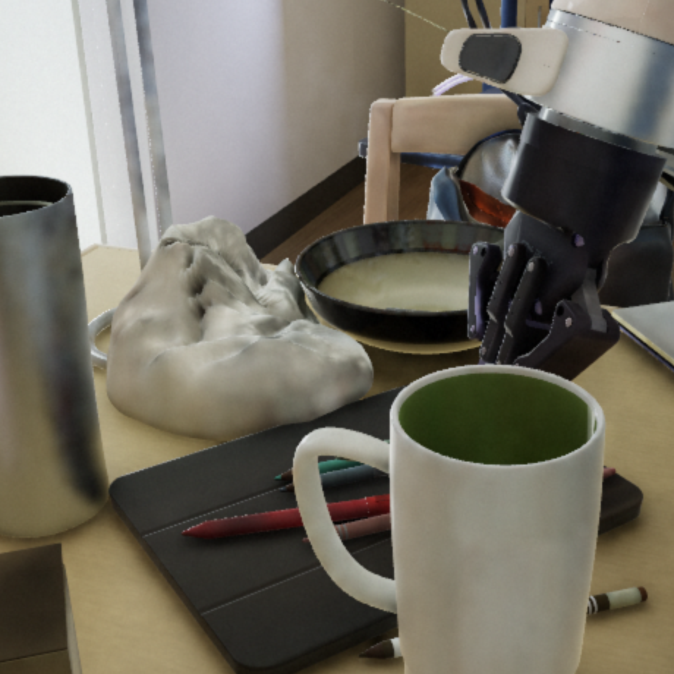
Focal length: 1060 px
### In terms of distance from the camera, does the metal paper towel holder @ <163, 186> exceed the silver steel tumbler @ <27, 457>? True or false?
true

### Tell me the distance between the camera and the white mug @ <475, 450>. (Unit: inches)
18.4

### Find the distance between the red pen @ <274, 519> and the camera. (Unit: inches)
22.6

